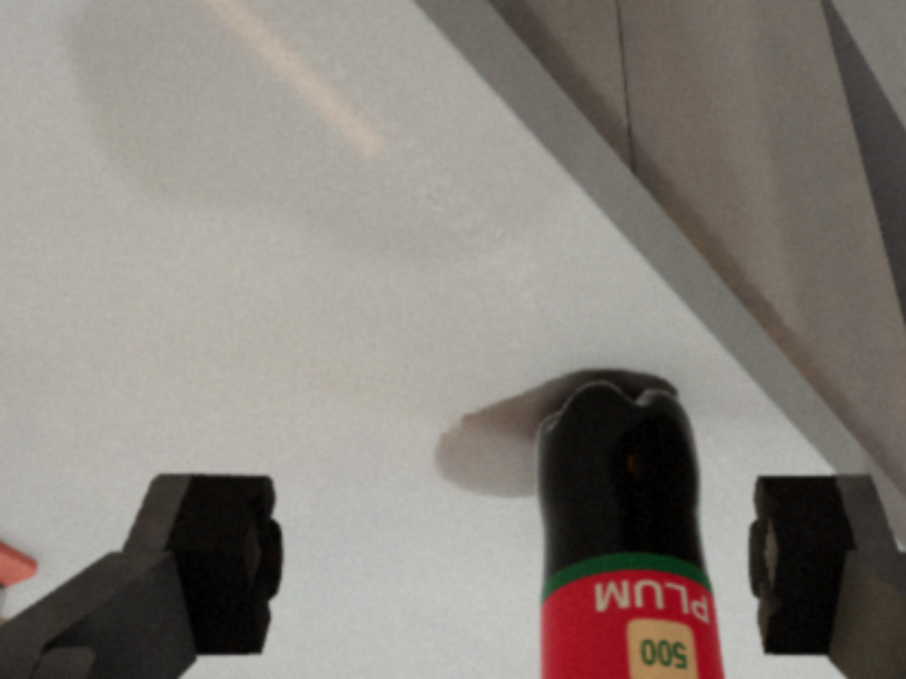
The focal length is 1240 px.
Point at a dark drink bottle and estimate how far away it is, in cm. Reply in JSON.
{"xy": [601, 511], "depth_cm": 43.5}
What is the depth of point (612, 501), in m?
0.436
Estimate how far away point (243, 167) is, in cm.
38.9
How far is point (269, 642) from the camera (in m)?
0.654
